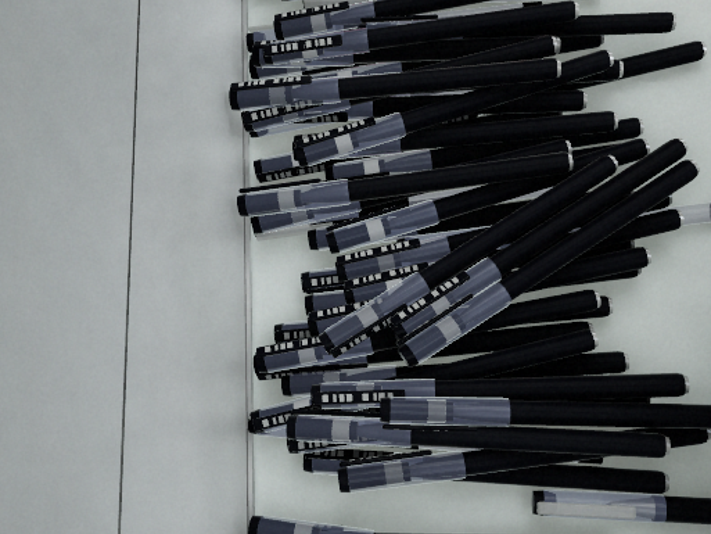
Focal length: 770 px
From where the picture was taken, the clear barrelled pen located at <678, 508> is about 301 mm away.
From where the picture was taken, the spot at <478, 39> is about 378 mm away.
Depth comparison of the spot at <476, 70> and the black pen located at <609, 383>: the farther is the spot at <476, 70>.
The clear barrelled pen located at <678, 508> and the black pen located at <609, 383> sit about 57 mm from each other.
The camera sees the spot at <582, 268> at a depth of 331 mm.
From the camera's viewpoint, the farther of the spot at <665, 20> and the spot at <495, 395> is the spot at <665, 20>.
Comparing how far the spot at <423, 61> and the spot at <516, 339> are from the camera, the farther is the spot at <423, 61>.
